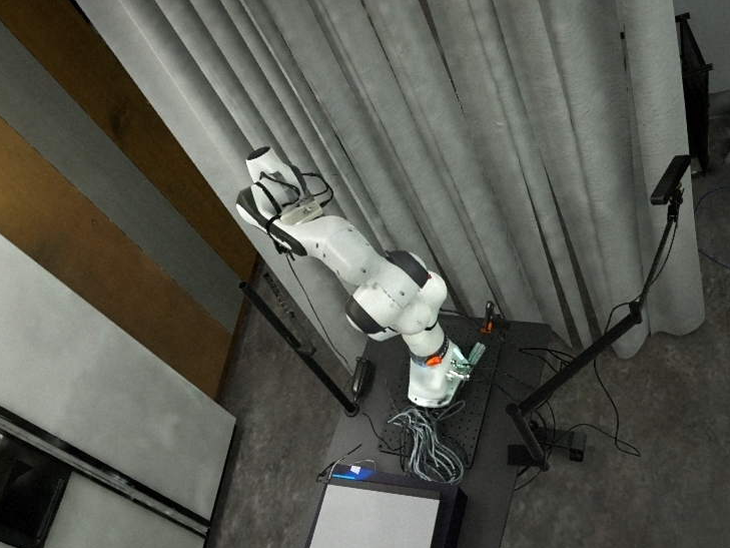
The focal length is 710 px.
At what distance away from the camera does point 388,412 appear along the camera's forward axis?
2.23m

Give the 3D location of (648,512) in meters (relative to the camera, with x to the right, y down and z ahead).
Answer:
(1.011, 0.850, 2.546)

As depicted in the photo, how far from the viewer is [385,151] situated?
2.25 m

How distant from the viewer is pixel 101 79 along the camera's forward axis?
9.584 ft

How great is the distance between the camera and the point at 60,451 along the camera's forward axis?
2.40 m

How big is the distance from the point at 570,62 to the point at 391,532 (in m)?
1.30

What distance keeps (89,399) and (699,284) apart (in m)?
2.25

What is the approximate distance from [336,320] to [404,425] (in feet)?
2.44

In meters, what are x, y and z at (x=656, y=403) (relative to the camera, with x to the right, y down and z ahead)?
(1.121, 0.497, 2.744)

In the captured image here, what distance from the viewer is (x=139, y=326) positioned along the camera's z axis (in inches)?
118.31

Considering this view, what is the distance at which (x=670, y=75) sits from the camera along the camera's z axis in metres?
1.79

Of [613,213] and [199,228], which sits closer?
[613,213]

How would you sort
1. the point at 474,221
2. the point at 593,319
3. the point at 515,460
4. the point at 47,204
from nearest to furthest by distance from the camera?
the point at 515,460, the point at 474,221, the point at 47,204, the point at 593,319

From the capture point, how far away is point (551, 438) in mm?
2734

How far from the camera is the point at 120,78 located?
9.924 ft

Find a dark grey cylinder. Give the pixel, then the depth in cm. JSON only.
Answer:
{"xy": [361, 368], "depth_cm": 232.7}

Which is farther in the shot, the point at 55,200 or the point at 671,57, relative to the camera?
the point at 55,200

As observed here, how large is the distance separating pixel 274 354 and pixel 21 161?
1.55 m
